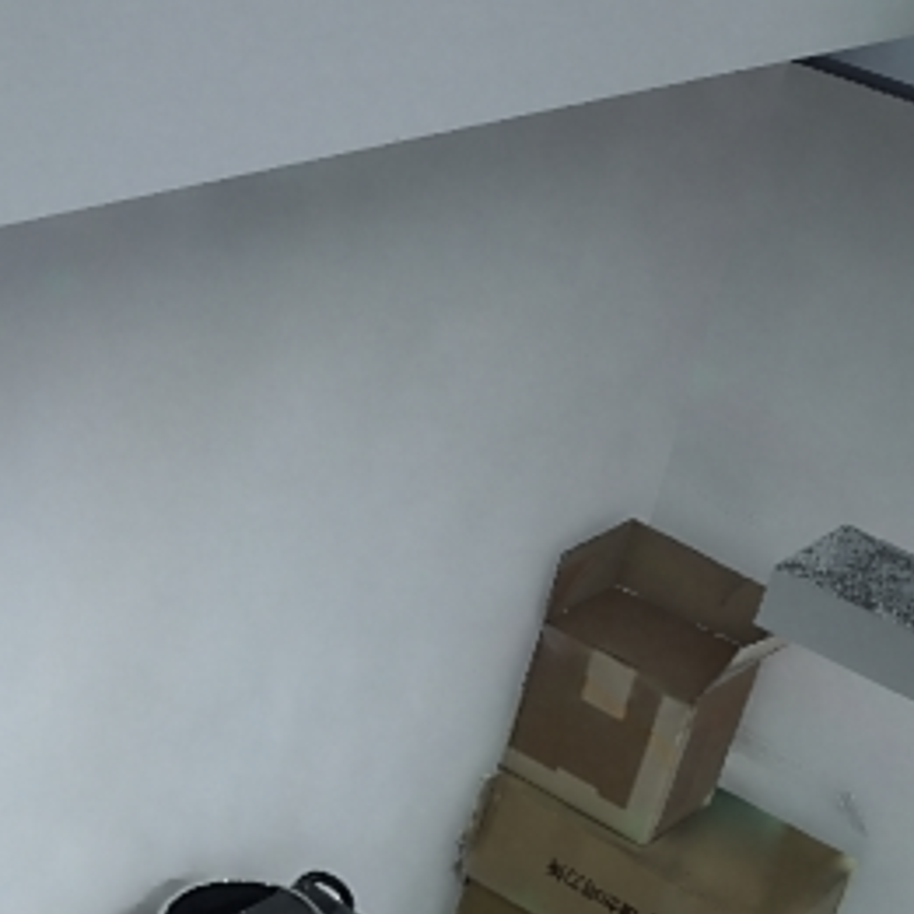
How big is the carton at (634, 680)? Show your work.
True span ~ 44.9 cm
Edge pixels: (570, 808), (700, 550)
Apparent span = sqrt((700 - 570)**2 + (808 - 550)**2) = 289 px
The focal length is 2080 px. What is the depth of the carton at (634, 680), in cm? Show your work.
Distance from the camera = focal length * true span / apparent span = 2080 * 44.9 / 289 = 323.2 cm
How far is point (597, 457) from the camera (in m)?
3.13
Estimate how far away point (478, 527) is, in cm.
292.0
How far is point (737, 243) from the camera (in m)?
3.16
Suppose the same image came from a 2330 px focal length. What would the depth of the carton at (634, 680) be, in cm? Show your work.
Distance from the camera = focal length * true span / apparent span = 2330 * 44.9 / 289 = 362.0 cm
